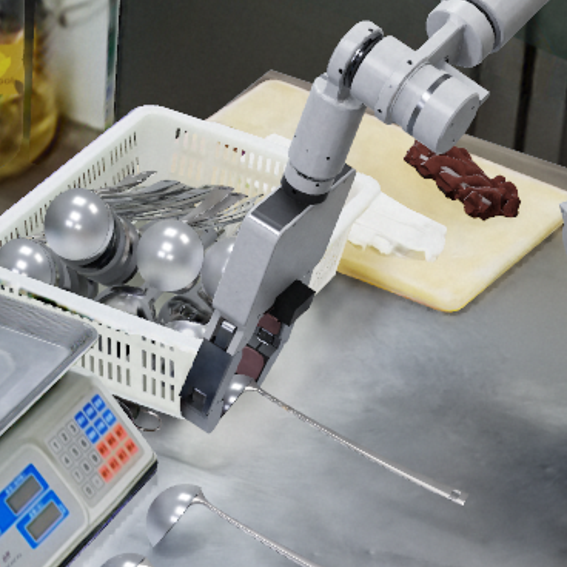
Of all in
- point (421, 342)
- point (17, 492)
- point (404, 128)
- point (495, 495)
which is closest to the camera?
point (404, 128)

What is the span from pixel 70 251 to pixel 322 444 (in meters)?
0.33

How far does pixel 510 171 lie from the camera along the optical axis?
3546 mm

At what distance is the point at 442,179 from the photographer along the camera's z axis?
346.8 cm

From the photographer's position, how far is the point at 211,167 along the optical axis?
11.111ft

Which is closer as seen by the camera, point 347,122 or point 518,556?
point 347,122

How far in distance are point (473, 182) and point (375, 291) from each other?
0.22m

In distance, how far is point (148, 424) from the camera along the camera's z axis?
3071mm

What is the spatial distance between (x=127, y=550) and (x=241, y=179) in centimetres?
69.3

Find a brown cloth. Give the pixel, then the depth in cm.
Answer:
(458,171), 348.0 cm

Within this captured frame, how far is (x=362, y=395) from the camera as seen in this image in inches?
123.94

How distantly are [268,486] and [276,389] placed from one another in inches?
6.99

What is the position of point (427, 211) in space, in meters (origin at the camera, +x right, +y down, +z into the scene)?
(0.170, -0.084, 3.447)

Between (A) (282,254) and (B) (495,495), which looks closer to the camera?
(A) (282,254)

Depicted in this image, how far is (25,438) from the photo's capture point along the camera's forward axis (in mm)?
2859

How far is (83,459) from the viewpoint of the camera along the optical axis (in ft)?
9.52

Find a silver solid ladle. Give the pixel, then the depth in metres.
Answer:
[173, 501], 2.853 metres

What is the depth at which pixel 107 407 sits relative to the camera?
295.8cm

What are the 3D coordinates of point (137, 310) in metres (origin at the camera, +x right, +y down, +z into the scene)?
(-0.153, 0.028, 3.079)
